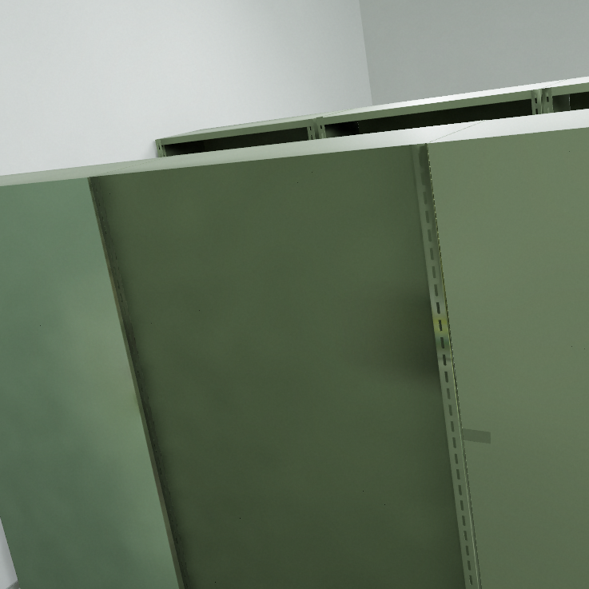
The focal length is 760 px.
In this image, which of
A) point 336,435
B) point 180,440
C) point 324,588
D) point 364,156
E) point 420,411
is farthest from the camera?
point 180,440

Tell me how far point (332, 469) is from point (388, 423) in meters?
0.242

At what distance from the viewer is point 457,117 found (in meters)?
3.295

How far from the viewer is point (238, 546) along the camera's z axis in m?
2.316

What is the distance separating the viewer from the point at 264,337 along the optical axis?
2.006m

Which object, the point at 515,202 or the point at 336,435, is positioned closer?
the point at 515,202

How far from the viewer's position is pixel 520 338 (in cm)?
160.8

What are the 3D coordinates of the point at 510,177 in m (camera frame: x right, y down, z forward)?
(0.431, -0.235, 1.513)

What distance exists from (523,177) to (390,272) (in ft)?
1.242

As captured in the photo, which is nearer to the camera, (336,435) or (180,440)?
(336,435)

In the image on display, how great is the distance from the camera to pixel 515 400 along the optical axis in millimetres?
1660

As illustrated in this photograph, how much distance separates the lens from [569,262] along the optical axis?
150.1cm

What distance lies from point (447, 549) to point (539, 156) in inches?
39.29

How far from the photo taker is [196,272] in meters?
2.068

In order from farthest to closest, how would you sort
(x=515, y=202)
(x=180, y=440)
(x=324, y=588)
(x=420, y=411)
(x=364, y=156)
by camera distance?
(x=180, y=440) > (x=324, y=588) > (x=420, y=411) > (x=364, y=156) > (x=515, y=202)

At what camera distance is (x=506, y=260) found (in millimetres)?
1572

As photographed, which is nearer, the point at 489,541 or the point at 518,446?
the point at 518,446

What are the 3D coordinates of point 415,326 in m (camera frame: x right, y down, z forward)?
(0.278, 0.074, 1.743)

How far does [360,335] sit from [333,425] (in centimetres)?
28.2

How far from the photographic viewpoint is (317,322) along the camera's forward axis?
74.55 inches

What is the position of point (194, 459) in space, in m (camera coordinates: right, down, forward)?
(-0.305, 0.503, 2.307)

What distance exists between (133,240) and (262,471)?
757 mm

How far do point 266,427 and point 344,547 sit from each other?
0.390 m
